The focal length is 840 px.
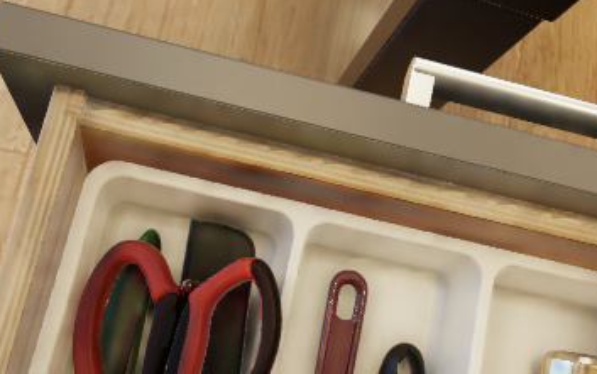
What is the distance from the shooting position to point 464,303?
0.409m

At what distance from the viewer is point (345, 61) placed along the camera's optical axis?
1270 mm

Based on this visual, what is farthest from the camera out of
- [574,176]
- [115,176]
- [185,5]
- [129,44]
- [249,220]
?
[185,5]

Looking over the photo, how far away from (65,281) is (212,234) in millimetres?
74

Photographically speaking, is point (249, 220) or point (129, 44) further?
point (249, 220)

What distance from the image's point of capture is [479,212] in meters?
0.367

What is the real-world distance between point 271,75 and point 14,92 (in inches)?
4.60

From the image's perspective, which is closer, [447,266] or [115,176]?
[115,176]

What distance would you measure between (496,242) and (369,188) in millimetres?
79

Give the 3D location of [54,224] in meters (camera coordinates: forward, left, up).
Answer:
(0.347, 0.100, -0.015)

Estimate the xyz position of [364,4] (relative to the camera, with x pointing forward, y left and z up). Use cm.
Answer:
(129.5, -10.3, 28.5)

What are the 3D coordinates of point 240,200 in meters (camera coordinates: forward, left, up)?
(0.384, 0.026, -0.006)

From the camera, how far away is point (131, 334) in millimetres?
394

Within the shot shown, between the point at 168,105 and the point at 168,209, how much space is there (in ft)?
0.281

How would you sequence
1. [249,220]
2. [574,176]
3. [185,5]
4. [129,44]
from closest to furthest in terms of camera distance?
[129,44] < [574,176] < [249,220] < [185,5]

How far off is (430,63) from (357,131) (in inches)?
2.53

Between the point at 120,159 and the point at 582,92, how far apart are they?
43.16 inches

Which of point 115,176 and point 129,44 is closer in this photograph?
point 129,44

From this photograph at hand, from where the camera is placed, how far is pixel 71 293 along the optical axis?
0.366 meters

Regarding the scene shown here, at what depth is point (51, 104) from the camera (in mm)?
337

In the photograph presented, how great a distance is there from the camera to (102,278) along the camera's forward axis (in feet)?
1.264

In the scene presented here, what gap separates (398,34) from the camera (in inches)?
27.76

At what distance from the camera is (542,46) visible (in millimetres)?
1335
